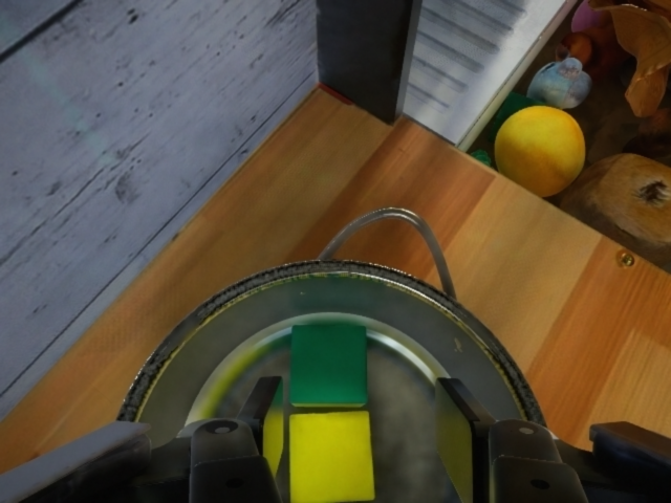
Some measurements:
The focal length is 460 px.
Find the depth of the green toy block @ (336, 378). 17.1 cm.
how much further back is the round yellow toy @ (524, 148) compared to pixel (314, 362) 12.7 cm.
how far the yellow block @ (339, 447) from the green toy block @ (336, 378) 2.4 cm.
